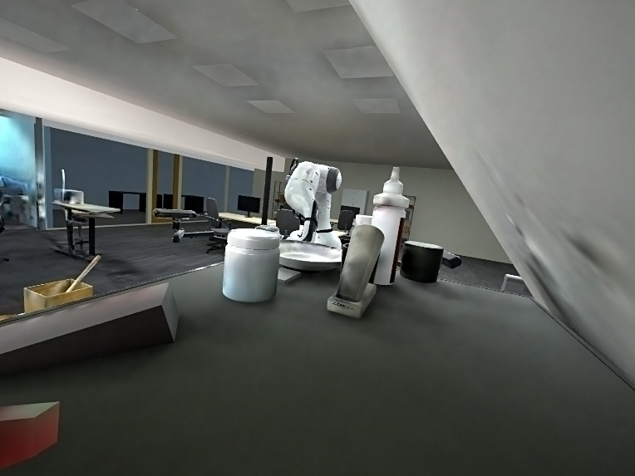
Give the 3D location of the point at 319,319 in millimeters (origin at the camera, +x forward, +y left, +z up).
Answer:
(273, -2, -82)

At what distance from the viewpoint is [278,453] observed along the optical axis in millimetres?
129

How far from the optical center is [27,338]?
0.17 meters

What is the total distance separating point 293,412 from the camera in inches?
6.06

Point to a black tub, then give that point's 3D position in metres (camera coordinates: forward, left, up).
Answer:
(415, 259), at (0.449, -0.161, -0.037)

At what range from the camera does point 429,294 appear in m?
0.39

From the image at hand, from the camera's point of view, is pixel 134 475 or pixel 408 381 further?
pixel 408 381

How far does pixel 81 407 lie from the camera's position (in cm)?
14.1

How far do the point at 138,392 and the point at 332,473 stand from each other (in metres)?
0.11

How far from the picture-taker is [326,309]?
11.78 inches

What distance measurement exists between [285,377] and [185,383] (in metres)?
0.06

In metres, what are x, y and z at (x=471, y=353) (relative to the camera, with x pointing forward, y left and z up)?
(0.242, -0.137, -0.103)

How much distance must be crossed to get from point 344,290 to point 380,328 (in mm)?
53

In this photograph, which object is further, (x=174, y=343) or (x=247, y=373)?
(x=174, y=343)

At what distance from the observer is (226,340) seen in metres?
0.22

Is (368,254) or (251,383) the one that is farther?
(368,254)

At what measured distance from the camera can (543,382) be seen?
0.21 m

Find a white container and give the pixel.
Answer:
(259, 262)

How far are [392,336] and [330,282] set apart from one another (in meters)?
0.15
